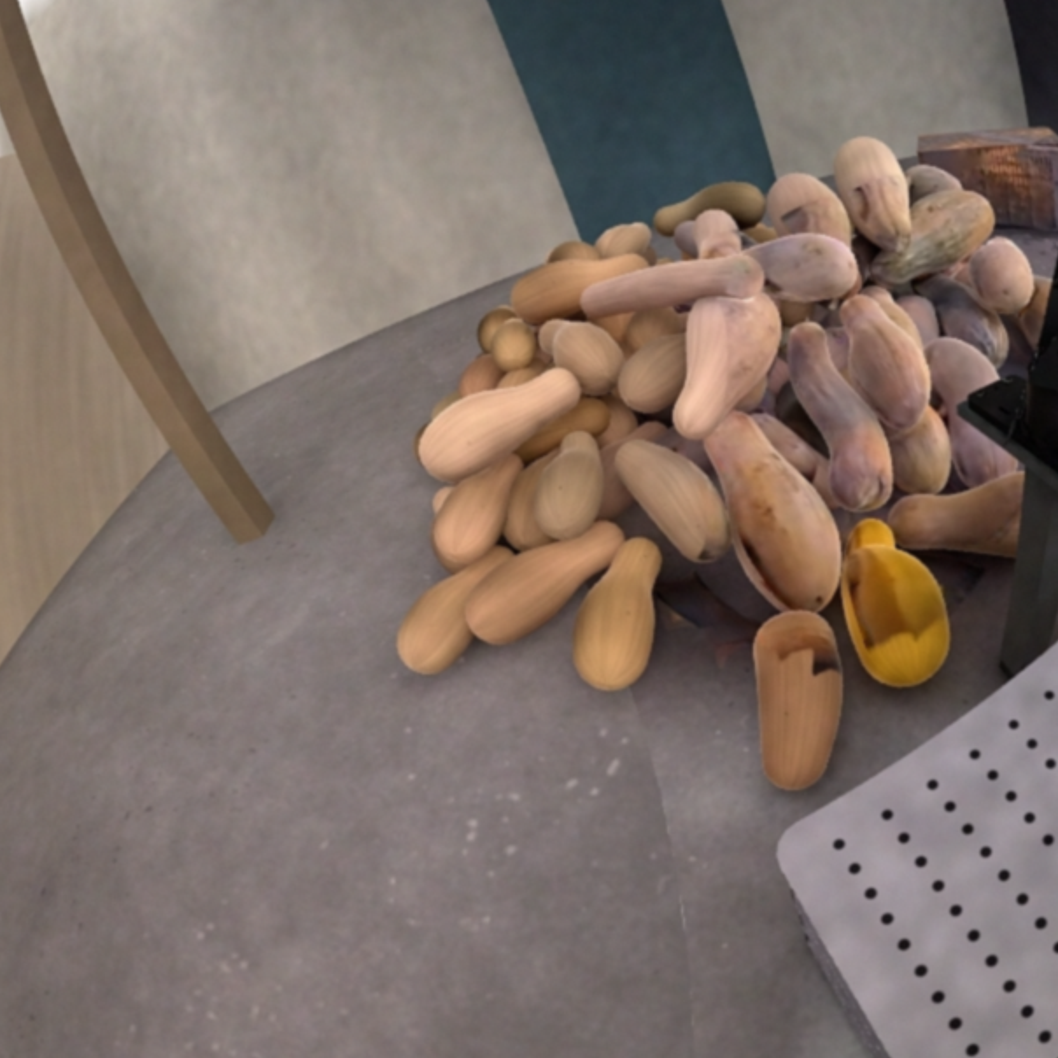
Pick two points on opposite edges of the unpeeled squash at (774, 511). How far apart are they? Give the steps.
Physical span ≈ 12.7 cm
Endpoints: (732, 532), (816, 491)
Span in the image = sqrt((816 - 732)^2 + (532 - 491)^2) = 93 px
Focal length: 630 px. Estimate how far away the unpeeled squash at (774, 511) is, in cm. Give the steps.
Depth = focal length * physical span / span in the image = 630 * 12.7 / 93 = 86.0 cm
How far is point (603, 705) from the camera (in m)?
0.82
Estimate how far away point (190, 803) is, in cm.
85.1
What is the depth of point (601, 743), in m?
0.77
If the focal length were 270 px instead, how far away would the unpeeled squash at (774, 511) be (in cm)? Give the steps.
Depth = focal length * physical span / span in the image = 270 * 12.7 / 93 = 36.9 cm
